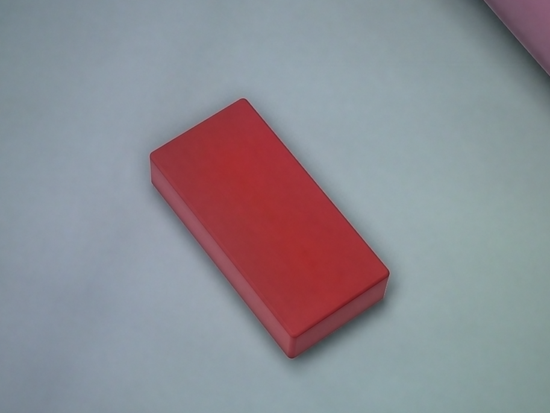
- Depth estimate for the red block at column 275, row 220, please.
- 37.3 cm
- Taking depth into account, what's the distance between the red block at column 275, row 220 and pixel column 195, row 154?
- 2.6 cm
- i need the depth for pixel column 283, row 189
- 37.7 cm
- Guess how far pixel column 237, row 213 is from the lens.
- 37.3 cm
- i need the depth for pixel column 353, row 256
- 36.9 cm
